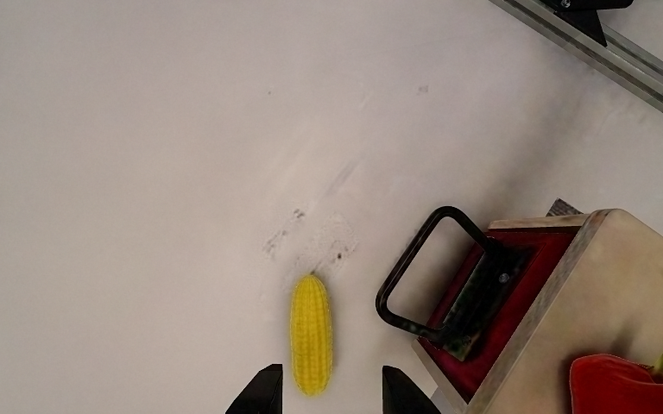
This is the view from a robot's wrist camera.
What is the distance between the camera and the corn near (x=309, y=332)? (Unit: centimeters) 19.3 centimetres.
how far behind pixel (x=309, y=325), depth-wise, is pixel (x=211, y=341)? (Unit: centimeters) 2.9 centimetres.
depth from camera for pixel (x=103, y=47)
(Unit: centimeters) 24.4 centimetres.
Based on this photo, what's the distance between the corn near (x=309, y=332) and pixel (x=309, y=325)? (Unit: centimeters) 0.5 centimetres.
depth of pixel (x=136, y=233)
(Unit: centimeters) 23.0 centimetres.
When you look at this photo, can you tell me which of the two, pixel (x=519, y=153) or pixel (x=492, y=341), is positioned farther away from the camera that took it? Pixel (x=519, y=153).
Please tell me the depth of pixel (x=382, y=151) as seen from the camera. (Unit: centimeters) 24.0 centimetres.
